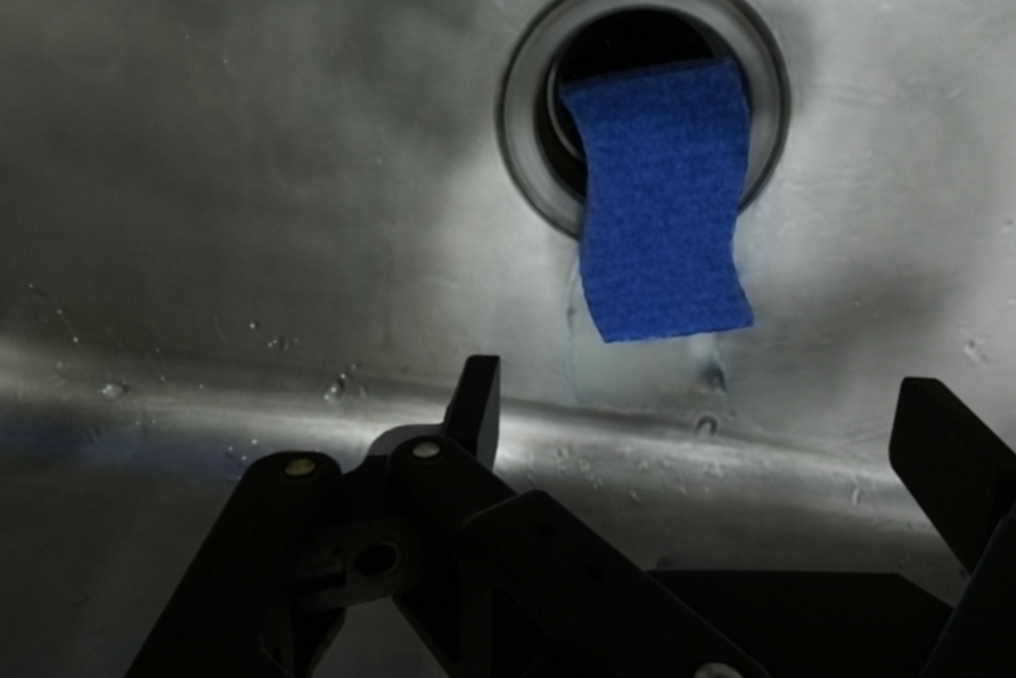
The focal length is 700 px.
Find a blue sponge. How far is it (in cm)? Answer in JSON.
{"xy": [631, 139], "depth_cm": 27.7}
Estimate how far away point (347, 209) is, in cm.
30.8
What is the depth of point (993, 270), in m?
0.30
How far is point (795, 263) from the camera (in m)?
0.31
